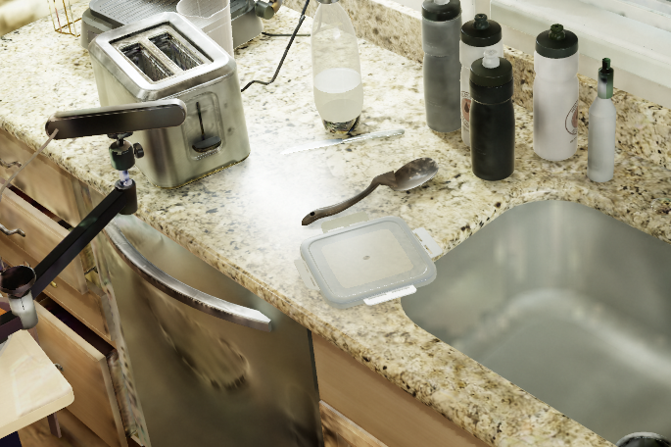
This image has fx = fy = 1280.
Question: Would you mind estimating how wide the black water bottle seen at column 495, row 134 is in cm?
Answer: 7cm

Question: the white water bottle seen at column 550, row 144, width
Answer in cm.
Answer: 7cm

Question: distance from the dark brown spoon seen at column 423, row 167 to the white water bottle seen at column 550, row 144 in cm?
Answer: 21cm

